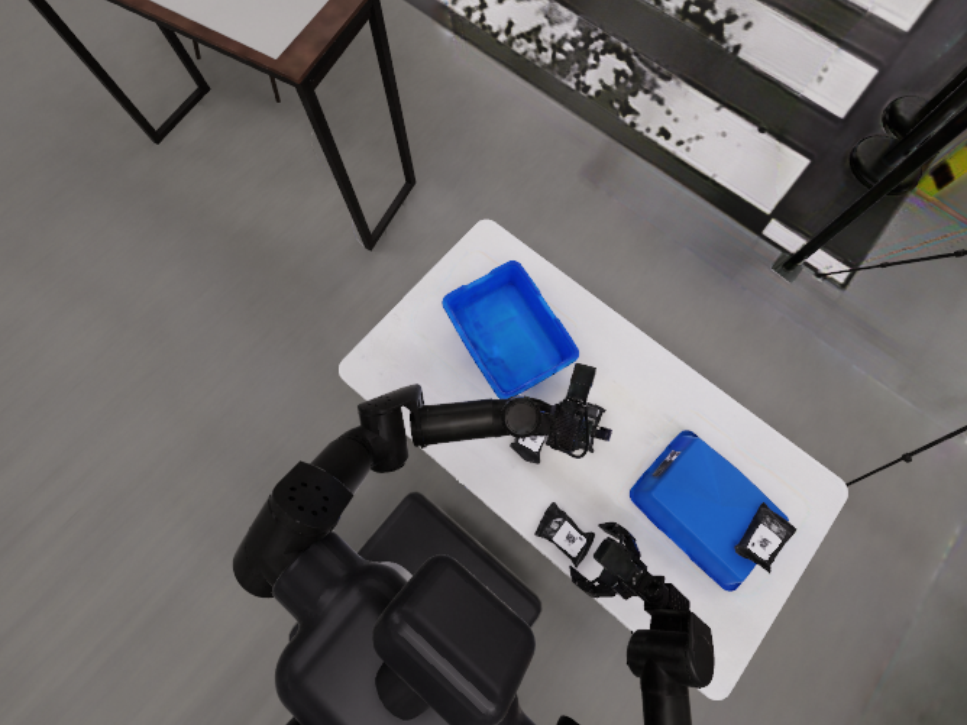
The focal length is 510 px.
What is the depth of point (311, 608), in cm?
58.4
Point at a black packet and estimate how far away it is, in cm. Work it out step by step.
Location: (566, 530)
Opposite edges: (543, 517), (587, 552)
Apparent size = √((587 - 543)² + (552 - 517)²) = 56 px
Physical size ≈ 12.7 cm
Depth = focal length × physical size / apparent size = 510 × 12.7 / 56 = 115.7 cm
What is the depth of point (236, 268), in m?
2.220
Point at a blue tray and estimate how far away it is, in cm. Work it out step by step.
Location: (701, 502)
Opposite edges: (676, 544), (743, 473)
Apparent size = √((743 - 676)² + (544 - 473)²) = 98 px
Physical size ≈ 22.9 cm
Depth = focal length × physical size / apparent size = 510 × 22.9 / 98 = 119.2 cm
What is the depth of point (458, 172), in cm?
238.7
